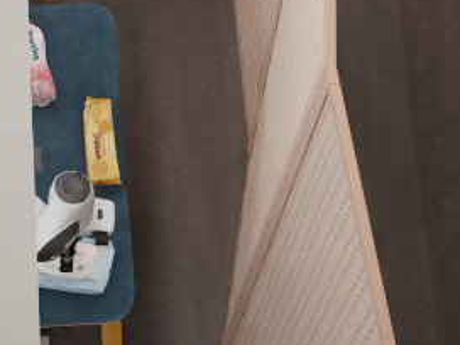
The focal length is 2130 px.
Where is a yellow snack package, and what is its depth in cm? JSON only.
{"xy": [102, 173], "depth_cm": 443.4}
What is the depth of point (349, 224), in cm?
348.3
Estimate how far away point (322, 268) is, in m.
3.747
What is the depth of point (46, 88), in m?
4.481
